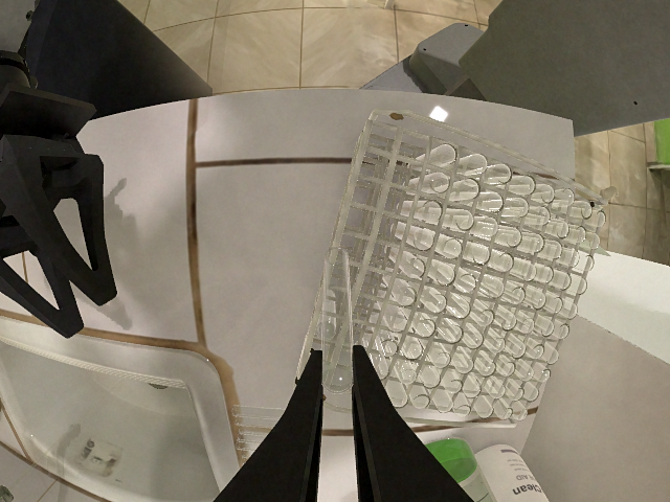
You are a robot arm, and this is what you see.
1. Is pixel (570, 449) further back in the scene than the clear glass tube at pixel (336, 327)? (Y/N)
Y
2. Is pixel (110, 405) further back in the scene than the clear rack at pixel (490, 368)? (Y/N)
Y
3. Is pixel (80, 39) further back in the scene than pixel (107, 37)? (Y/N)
N
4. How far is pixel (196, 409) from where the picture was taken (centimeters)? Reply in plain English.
The range from the camera to pixel (196, 409) is 26.3cm.
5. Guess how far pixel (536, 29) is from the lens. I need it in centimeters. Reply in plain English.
The depth of pixel (536, 29) is 22.3cm.
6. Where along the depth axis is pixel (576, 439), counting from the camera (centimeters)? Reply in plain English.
Pixel (576, 439) is at a depth of 19.9cm.
